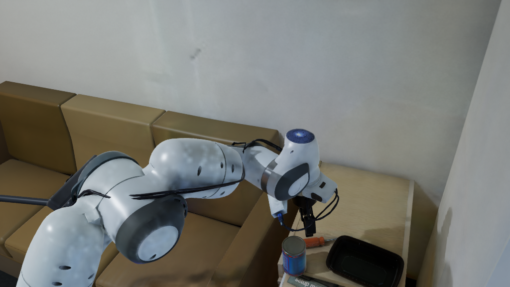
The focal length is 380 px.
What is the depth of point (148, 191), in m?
0.600
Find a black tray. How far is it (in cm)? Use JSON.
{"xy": [382, 269], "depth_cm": 122.1}
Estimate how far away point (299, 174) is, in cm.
89.1
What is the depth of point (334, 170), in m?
1.611
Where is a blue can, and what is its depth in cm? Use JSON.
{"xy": [291, 257], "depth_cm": 117.2}
